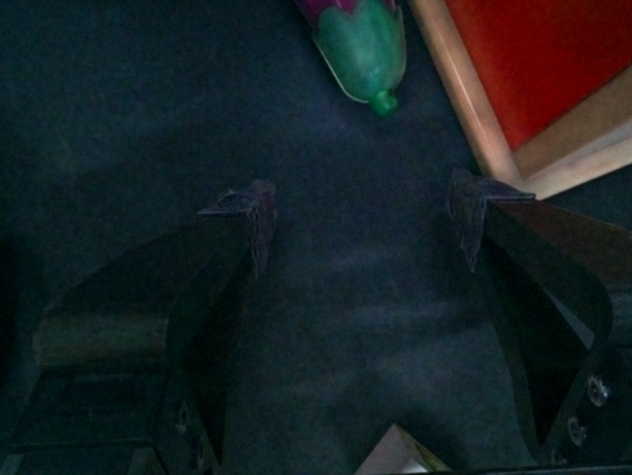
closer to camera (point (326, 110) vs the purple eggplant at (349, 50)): the purple eggplant at (349, 50)
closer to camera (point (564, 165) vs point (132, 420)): point (132, 420)
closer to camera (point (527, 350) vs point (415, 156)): point (527, 350)
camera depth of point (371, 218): 17.1 cm
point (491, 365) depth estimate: 16.5 cm
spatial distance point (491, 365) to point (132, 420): 12.7 cm
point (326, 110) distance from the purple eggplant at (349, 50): 2.8 cm
